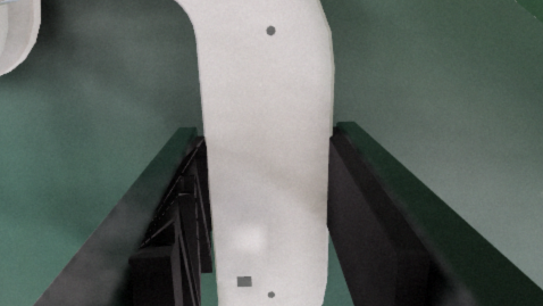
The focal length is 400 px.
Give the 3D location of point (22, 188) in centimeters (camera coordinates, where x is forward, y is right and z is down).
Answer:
(12.5, -7.9, 1.1)

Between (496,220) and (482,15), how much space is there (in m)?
0.068

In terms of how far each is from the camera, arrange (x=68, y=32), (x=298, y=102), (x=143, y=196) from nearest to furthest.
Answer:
(x=143, y=196)
(x=298, y=102)
(x=68, y=32)

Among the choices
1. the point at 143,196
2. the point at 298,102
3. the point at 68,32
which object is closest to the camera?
the point at 143,196

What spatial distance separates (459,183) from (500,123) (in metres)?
0.022

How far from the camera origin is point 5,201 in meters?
0.126

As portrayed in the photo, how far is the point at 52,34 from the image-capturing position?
0.110m

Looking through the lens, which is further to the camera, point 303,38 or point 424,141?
point 424,141

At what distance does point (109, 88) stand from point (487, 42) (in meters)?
0.109

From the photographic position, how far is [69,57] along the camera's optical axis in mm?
112

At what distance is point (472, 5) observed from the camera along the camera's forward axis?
114 mm

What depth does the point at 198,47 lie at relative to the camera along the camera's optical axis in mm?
70

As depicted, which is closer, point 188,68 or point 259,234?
point 259,234

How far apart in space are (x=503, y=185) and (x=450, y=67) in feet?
0.149

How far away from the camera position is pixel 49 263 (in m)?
0.135

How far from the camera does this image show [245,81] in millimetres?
72

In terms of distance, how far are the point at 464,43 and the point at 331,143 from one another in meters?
0.068

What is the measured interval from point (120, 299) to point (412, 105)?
0.353 ft

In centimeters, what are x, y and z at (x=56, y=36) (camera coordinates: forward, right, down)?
(11.0, -5.9, -3.2)

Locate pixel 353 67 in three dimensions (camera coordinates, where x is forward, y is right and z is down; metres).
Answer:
(0.118, 0.024, -0.024)

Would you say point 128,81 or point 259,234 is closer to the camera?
point 259,234

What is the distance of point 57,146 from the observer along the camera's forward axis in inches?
4.75

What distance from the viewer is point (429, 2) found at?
0.113m
